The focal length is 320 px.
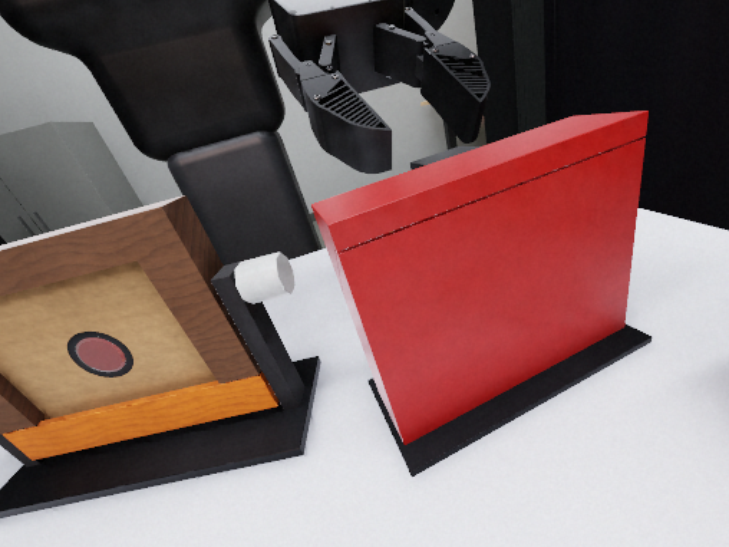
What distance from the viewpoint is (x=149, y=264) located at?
0.495 feet

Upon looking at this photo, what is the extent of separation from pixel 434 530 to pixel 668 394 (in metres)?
0.123

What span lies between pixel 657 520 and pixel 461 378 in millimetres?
80

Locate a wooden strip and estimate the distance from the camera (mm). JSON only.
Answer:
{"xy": [105, 432], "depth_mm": 202}

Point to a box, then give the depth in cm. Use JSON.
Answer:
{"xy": [535, 282], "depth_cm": 14.3}

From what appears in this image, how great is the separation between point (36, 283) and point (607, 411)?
26.7 cm

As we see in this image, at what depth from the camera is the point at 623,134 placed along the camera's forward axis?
0.418 ft

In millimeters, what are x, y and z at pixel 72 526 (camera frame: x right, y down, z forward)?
(-149, 130, 179)

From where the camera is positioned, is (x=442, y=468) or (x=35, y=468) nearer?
(x=442, y=468)

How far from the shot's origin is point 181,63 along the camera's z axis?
46.0 centimetres

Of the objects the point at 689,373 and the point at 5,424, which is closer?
the point at 689,373

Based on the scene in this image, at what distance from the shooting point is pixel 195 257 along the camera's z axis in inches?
5.99

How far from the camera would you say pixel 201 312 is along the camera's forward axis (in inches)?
6.38

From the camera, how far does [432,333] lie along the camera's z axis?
0.136 meters

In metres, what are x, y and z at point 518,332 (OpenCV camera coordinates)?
(0.075, 0.028, 0.151)

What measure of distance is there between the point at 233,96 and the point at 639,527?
58.9cm

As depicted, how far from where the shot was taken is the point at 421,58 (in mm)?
197

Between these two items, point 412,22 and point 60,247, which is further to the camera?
point 412,22

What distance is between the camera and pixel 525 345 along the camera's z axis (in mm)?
156
